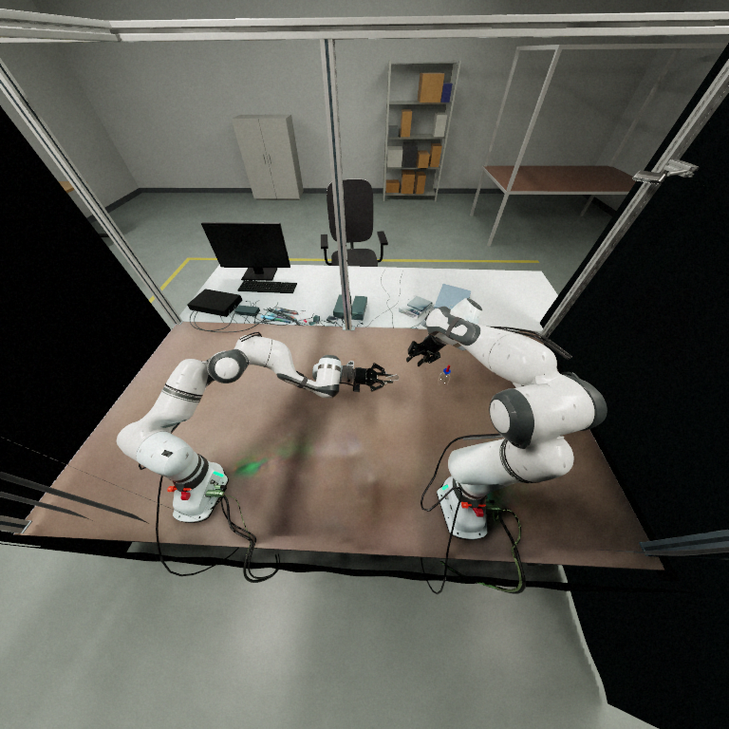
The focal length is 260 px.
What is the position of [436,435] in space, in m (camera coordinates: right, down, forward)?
(0.338, 0.333, 1.238)

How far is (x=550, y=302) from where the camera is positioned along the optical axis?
1890 mm

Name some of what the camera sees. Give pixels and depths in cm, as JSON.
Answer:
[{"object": "computer", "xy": [214, 302], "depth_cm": 183.2}, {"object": "keyboard", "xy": [252, 286], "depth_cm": 201.3}, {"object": "screen", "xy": [233, 247], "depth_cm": 193.7}]

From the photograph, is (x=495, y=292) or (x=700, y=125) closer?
(x=700, y=125)

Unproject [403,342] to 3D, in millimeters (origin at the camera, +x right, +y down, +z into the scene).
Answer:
(245, -139, 1637)

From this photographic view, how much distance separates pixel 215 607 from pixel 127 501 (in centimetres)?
81.6

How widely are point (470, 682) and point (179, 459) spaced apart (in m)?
1.638

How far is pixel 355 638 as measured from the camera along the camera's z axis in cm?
131.2

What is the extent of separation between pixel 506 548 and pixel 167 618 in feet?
5.633

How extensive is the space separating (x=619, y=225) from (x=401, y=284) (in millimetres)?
1218

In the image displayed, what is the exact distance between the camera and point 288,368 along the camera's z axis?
0.989 meters

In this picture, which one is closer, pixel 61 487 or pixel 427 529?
pixel 427 529

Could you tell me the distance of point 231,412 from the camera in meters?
1.324

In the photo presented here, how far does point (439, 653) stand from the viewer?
127.7 centimetres

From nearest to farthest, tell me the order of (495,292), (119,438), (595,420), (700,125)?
(595,420) < (119,438) < (700,125) < (495,292)

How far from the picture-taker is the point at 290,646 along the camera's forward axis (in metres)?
1.295

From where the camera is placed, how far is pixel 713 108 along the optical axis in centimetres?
86.2

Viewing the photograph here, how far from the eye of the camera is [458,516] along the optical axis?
3.092 ft
